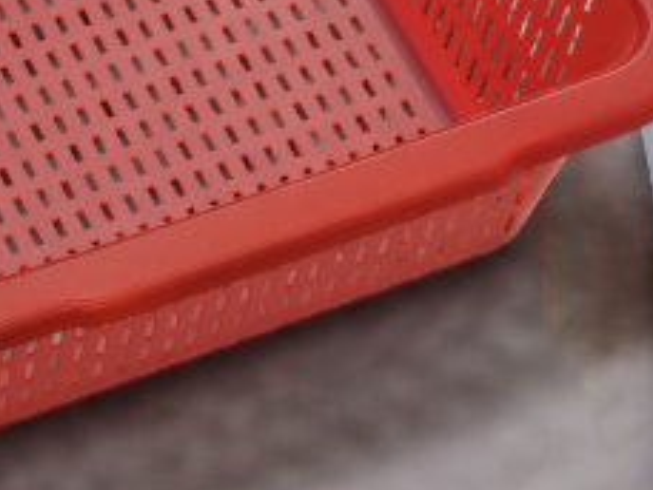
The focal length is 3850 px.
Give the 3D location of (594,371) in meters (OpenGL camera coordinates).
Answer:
(0.077, -0.036, -1.105)

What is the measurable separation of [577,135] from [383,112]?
0.146 m

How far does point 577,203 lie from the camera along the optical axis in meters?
1.142

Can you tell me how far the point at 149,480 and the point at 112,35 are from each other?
159mm

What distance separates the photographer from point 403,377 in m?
1.102

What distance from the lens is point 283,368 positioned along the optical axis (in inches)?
43.43

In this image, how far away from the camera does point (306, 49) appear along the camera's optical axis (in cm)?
116.9

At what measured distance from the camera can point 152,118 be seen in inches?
45.34

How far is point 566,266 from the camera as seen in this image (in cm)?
112.8

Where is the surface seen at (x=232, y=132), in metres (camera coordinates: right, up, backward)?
(-0.028, 0.034, -1.155)

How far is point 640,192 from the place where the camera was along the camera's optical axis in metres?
1.145

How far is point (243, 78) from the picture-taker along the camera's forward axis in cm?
116.2

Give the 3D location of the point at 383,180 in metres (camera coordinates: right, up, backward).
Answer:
(0.015, 0.017, -1.011)

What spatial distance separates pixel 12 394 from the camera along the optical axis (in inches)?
41.84

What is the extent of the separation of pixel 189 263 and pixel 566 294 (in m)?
0.166
